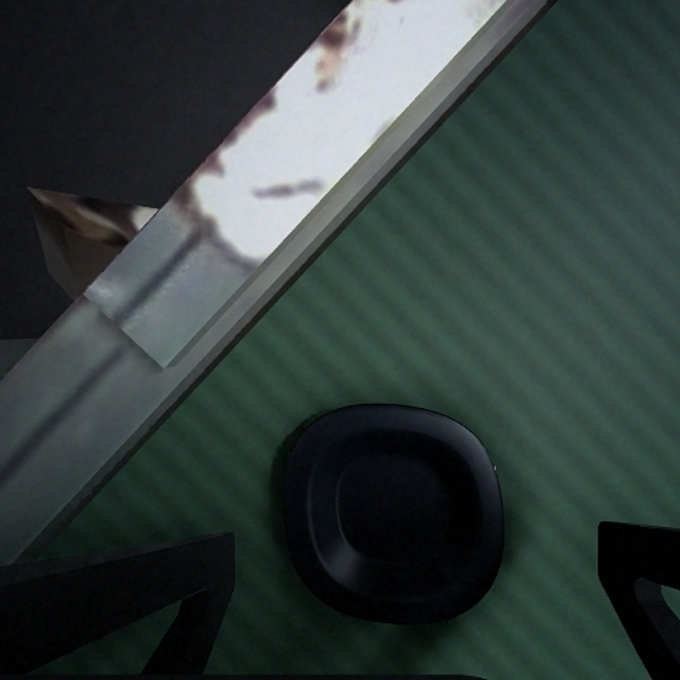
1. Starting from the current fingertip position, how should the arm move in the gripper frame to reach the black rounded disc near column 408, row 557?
Left by 0.001 m; down by 0.011 m; forward by 0.019 m.
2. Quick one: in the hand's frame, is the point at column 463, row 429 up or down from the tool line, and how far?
Up by 0.028 m.
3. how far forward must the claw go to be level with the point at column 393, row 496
0.019 m.
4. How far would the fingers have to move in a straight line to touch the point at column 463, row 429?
0.034 m.
